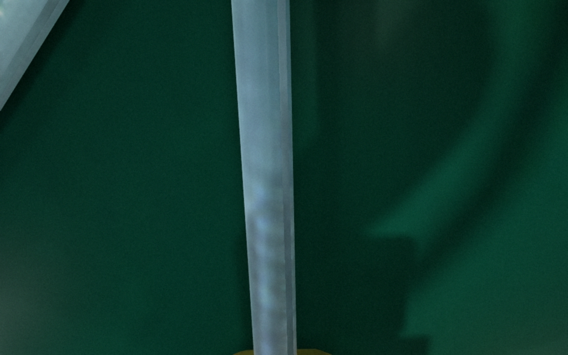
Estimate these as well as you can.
I'd like the distance from the camera to the translucent glue stick at (269, 283).
Around 2.3 inches
What's the distance to pixel (280, 328) from the camera position?
Around 2.5 inches
Between pixel (257, 318) and the translucent glue stick at (269, 283), how far is it?
Around 0.3 inches
Compute the depth of pixel (252, 303) in camera coordinates.
Around 2.5 inches
Along the viewing direction, how far away is pixel (257, 318)?
Around 2.5 inches
Depth estimate for pixel (264, 352), please.
Around 2.5 inches
What distance separates pixel (252, 303) from pixel (268, 39)?
Around 1.6 inches
Tell me the distance between pixel (264, 352) and pixel (267, 325).
Around 0.2 inches
